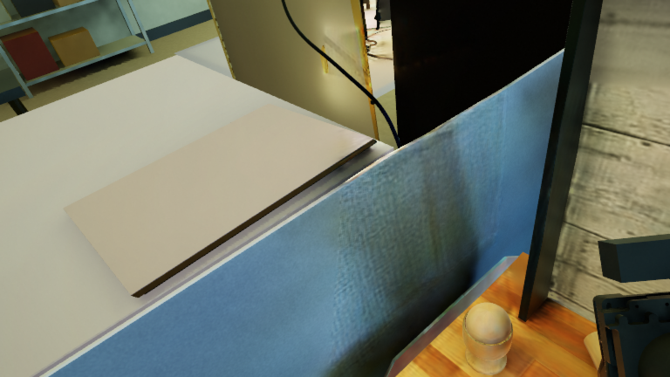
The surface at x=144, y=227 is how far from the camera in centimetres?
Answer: 44.0
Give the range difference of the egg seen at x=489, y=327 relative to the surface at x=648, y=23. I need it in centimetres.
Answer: 11.1
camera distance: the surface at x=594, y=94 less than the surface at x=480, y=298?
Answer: yep
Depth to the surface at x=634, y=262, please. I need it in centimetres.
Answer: 27.4
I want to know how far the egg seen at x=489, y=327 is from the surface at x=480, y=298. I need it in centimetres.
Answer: 11.5
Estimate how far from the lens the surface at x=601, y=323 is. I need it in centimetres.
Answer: 32.5
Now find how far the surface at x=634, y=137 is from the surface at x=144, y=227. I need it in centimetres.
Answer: 45.1
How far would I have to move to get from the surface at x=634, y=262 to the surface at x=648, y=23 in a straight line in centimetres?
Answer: 16.1
